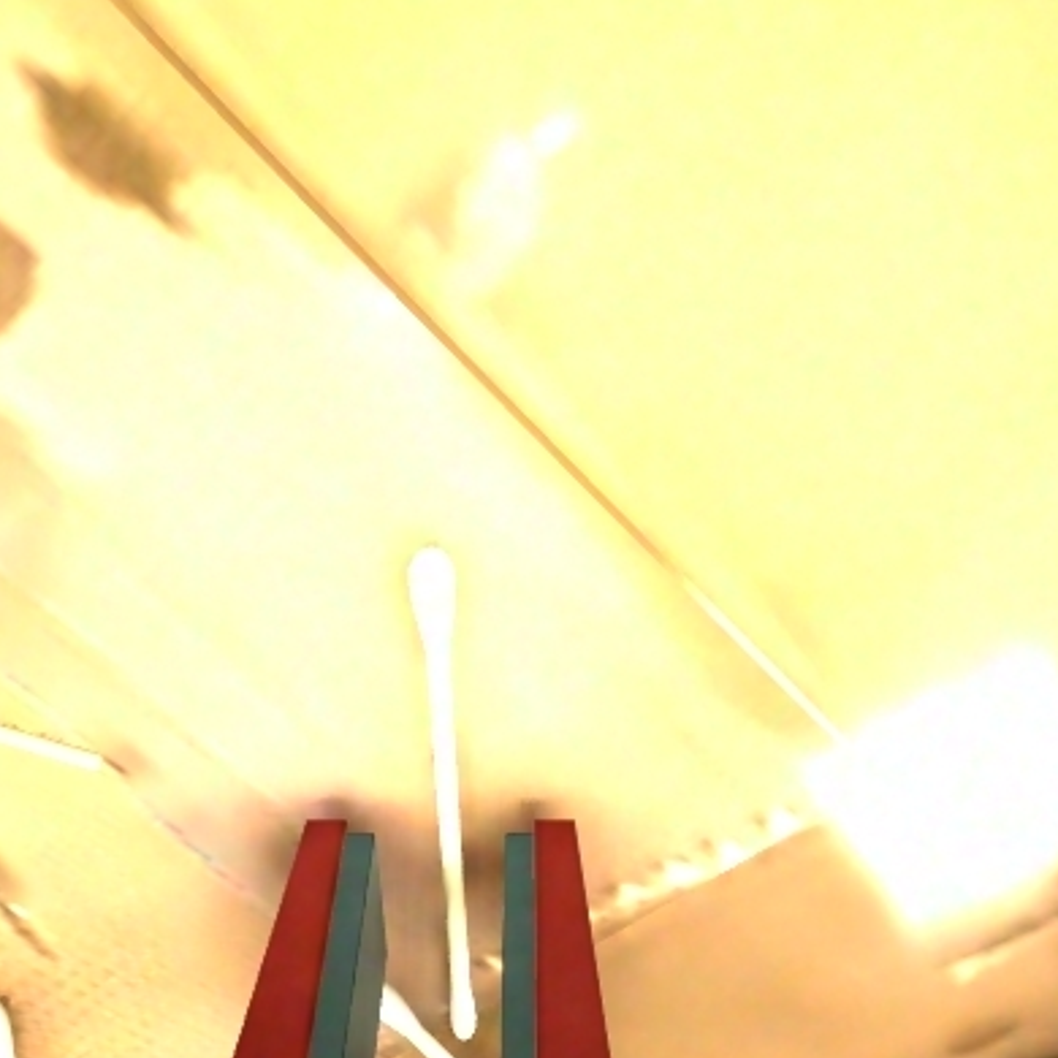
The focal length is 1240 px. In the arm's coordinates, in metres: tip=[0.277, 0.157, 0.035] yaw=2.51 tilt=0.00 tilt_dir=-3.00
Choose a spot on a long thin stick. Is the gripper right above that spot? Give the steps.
Long thin stick: pixel (28, 741)
Spot straight below the gripper: (445, 871)
Gap right in the image ≈ -0.042 m
Gap up in the image ≈ 0.019 m
Image right, in the arm's axes = (cos(yaw), sin(yaw)) = (cos(2.51), sin(2.51)) = (-0.807, 0.590)
Image up, in the arm's axes = (-sin(yaw), cos(yaw)) = (-0.590, -0.807)
Move = gap right × image right + gap up × image up = -0.042 × (-0.807, 0.590) + 0.019 × (-0.590, -0.807) = (0.023, -0.040) m
Target = tip + move = (0.277, 0.157) + (0.023, -0.040) = (0.300, 0.117) m
Distance to move = √(0.023² + (-0.040)²) = 0.046 m
Lined up (within 0.02 m)? 0.046 ≥ 0.02, so no
